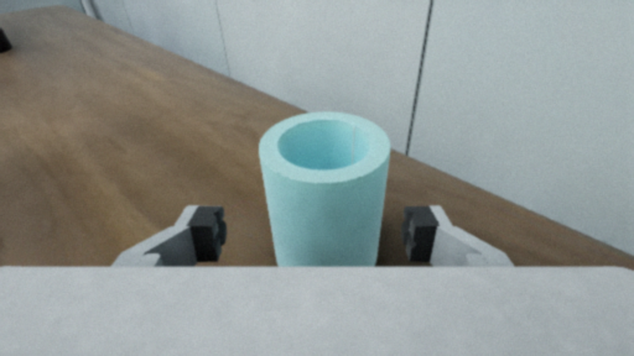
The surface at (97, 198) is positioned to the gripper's left.
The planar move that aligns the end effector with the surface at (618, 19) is 180 mm right and 75 mm up.
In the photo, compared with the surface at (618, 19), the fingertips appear lower.
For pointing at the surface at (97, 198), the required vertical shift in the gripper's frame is down.
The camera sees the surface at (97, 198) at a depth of 260 mm.
